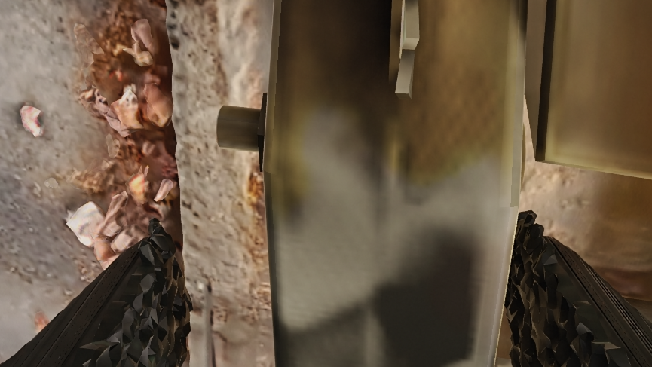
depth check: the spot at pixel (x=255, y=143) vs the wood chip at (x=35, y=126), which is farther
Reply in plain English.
The wood chip at (x=35, y=126).
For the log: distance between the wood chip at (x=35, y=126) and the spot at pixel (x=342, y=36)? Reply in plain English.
roughly 1237 millimeters
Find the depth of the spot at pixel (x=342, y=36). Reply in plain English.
81 millimeters.
